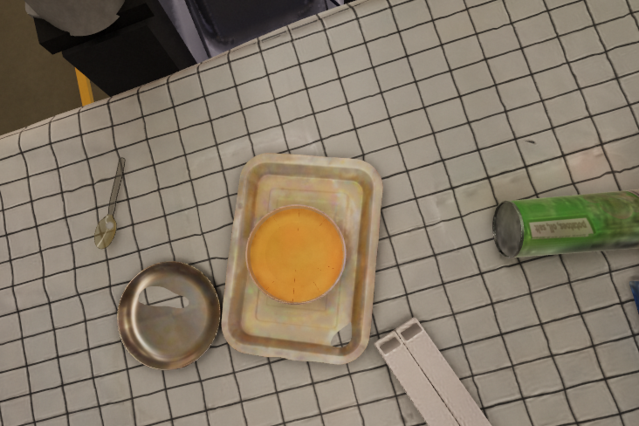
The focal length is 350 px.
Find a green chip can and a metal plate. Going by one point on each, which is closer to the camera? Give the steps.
Green chip can: at (562, 228), depth ≈ 36.5 cm
Metal plate: at (169, 327), depth ≈ 46.1 cm
Compare the depths: 36.5 < 46.1
Closer to the camera: green chip can
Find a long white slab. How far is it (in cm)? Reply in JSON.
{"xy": [435, 389], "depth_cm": 40.7}
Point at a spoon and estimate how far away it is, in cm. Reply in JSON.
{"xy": [101, 230], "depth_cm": 48.3}
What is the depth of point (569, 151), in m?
0.44
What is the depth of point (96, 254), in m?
0.49
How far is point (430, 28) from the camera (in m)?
0.47
